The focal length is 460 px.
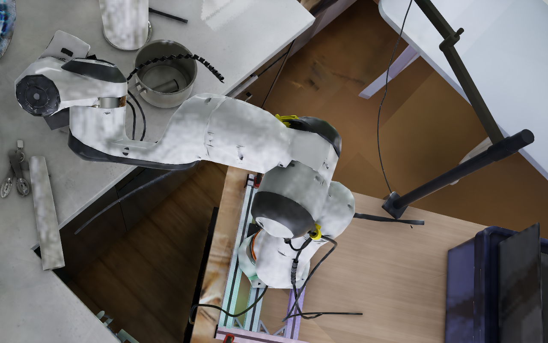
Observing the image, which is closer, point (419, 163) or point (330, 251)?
point (330, 251)

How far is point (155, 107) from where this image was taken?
132.1 cm

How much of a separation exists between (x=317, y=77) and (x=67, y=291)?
185.3cm

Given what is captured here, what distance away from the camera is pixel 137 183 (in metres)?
1.506

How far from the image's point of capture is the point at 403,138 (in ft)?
8.564

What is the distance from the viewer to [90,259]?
71.75 inches

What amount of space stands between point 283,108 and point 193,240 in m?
0.856

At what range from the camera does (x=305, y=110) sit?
250.8cm

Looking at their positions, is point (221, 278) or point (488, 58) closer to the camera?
point (221, 278)

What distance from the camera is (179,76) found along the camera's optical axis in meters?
1.367

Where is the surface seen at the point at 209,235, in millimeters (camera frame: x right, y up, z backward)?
(-297, -293, -2101)

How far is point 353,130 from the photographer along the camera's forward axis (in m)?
2.543

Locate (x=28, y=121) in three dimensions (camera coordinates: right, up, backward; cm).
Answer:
(-65.3, 13.4, -122.0)

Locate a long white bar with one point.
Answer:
(45, 235)

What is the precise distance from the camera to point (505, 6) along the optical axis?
2.080 meters

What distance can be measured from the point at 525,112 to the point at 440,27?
3.249 feet

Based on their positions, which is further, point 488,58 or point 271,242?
point 488,58

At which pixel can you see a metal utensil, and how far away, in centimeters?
(14, 160), 116.8 centimeters

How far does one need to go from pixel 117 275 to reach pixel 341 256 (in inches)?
41.44
